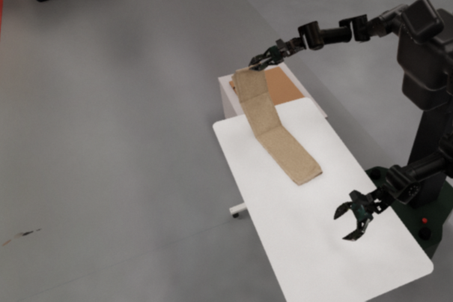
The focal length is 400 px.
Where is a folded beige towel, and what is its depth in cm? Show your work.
Pixel: (285, 158)
Edge pixels: (240, 68), (305, 182)
Span in the image = √((305 − 240)² + (182 − 68)²) = 131 px
Physical span ≈ 65.4 cm
Distance from the camera = focal length × physical span ÷ span in the image = 400 × 65.4 ÷ 131 = 199.7 cm
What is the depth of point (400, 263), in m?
1.598
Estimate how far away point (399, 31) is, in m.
1.616
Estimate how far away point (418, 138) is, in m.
2.061
